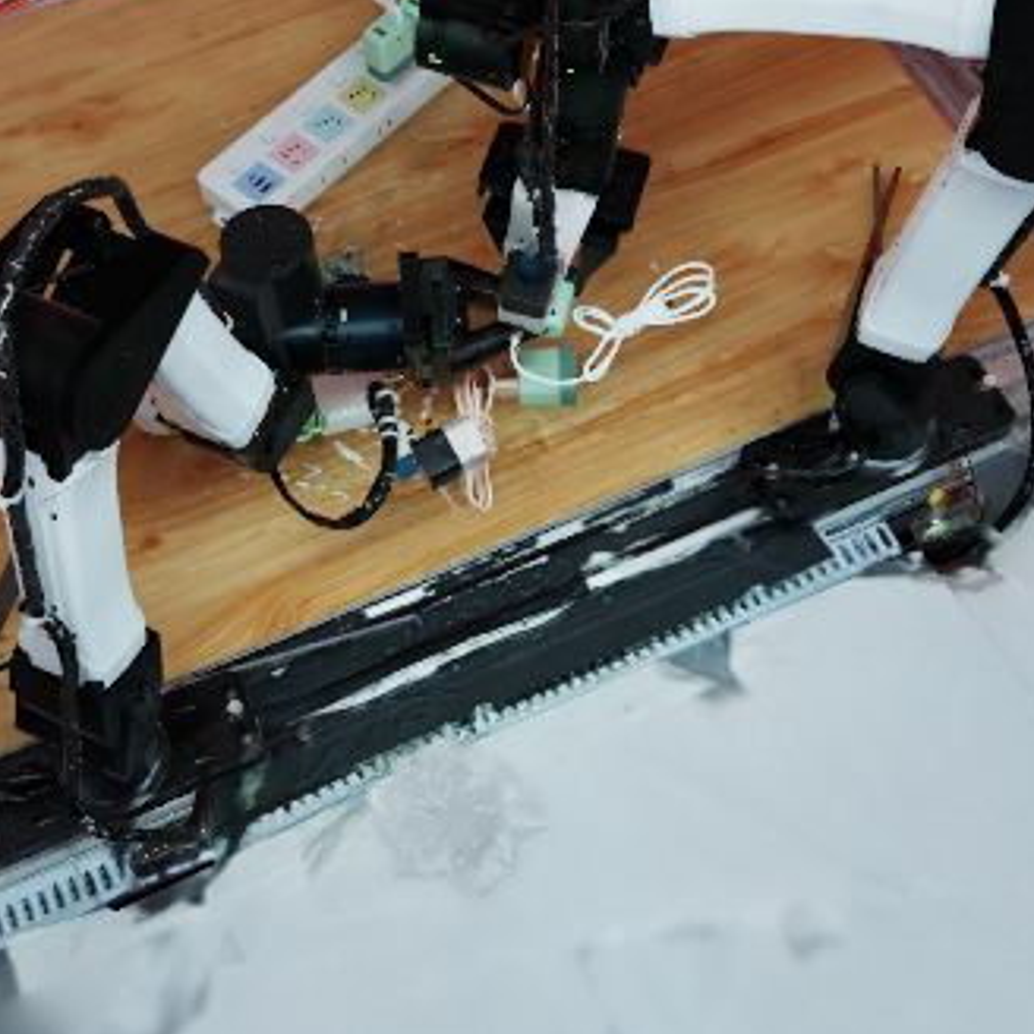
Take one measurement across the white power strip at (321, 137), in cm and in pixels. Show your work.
Actual span: about 8.3 cm
Opposite edges: (289, 97), (348, 169)
Span in pixels = sqrt((348 - 289)^2 + (169 - 97)^2) = 93 px
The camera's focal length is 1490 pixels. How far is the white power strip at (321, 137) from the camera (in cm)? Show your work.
Depth = focal length * actual span / span in pixels = 1490 * 8.3 / 93 = 133.0 cm
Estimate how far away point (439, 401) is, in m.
1.18
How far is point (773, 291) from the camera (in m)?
1.20
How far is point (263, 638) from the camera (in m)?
1.09
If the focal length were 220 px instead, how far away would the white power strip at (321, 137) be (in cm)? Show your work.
Depth = focal length * actual span / span in pixels = 220 * 8.3 / 93 = 19.6 cm
